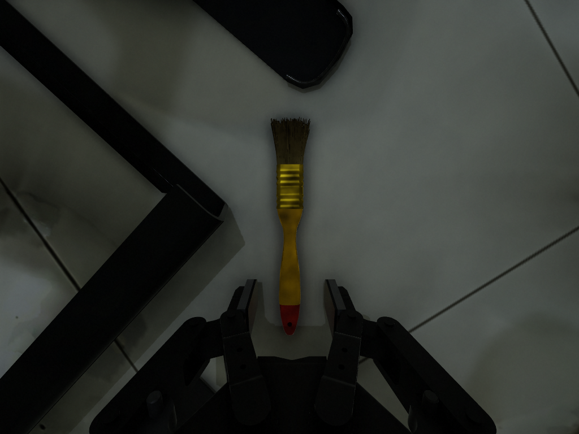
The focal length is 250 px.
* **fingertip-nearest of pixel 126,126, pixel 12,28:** pixel 126,126
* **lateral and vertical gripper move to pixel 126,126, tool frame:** 0.125 m left and 0.116 m up
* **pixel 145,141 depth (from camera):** 0.188 m
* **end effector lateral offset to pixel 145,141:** 0.112 m left
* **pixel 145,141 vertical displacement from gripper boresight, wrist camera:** 0.105 m up
